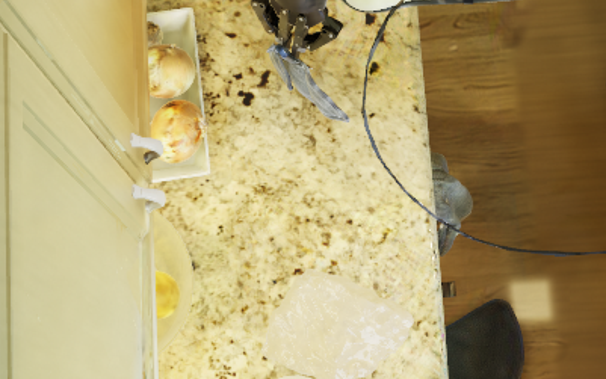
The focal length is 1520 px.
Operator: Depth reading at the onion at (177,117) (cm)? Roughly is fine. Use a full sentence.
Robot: The onion at (177,117) has a depth from the camera of 225 cm.
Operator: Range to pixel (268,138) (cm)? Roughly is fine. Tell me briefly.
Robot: Pixel (268,138) sits 234 cm from the camera.
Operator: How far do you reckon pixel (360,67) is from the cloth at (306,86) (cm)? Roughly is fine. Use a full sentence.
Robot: The distance separating pixel (360,67) and the cloth at (306,86) is roughly 18 cm.
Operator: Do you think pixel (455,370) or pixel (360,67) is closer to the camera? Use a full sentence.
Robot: When pixel (455,370) and pixel (360,67) are compared by distance to the camera, the closer is pixel (360,67).
